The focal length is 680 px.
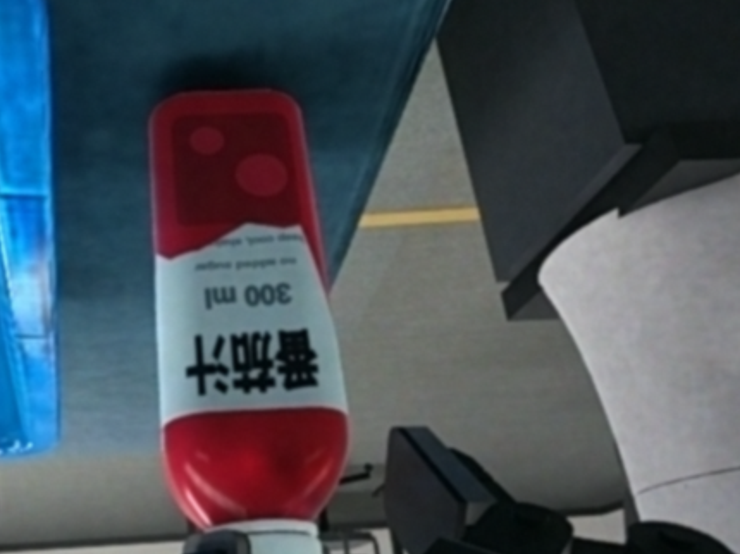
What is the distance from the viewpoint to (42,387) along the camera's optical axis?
10.65 inches

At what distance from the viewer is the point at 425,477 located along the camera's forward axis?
12.8 cm

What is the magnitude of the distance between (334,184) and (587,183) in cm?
14.0

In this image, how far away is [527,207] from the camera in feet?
1.569

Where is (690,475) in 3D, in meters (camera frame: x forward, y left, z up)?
(0.371, -0.145, -0.100)

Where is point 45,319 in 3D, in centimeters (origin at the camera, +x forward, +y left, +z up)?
(21.8, 11.3, -1.4)

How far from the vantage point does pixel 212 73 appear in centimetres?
28.3

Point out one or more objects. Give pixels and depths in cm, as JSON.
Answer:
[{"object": "red white juice bottle", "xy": [281, 391], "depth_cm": 21.0}]

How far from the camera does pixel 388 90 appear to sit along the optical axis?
318mm

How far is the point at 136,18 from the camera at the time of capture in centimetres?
25.1

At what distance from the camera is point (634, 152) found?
0.404 metres

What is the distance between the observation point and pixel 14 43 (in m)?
0.124
